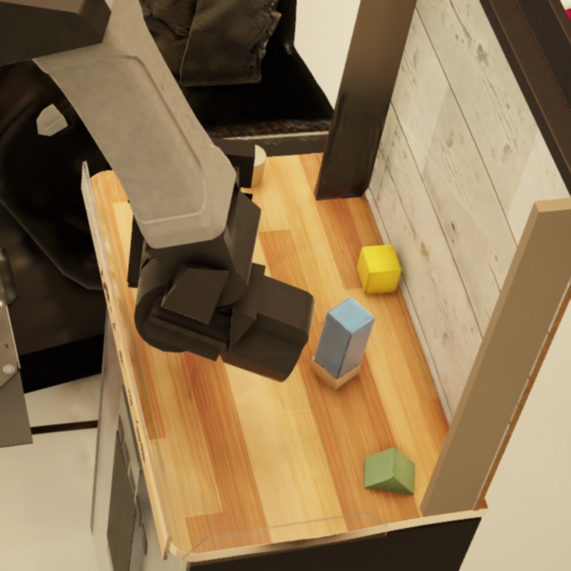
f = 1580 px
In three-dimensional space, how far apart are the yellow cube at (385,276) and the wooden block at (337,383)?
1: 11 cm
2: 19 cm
1
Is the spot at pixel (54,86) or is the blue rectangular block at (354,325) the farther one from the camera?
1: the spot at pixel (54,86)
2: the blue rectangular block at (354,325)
1
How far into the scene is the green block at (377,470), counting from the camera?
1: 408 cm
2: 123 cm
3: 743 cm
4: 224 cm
2
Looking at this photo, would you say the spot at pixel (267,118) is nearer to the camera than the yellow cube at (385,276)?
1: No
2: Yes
1
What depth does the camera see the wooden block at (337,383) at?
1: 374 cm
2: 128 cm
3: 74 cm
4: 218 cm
2
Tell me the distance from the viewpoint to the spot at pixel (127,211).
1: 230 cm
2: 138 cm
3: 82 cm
2
